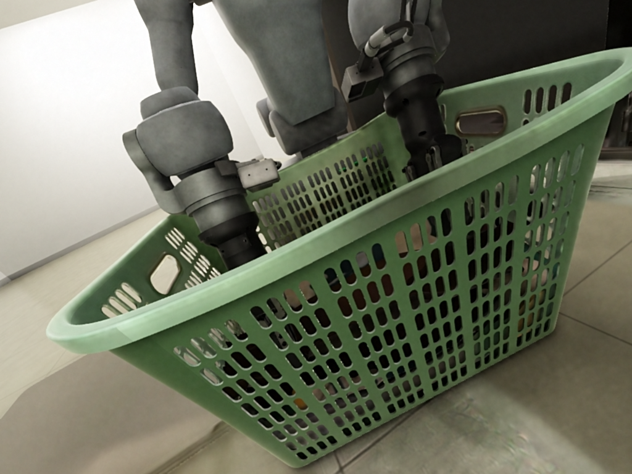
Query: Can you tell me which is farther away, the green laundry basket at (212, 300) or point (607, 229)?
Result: point (607, 229)
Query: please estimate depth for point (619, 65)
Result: 21cm
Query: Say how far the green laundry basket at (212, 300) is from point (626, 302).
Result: 54cm
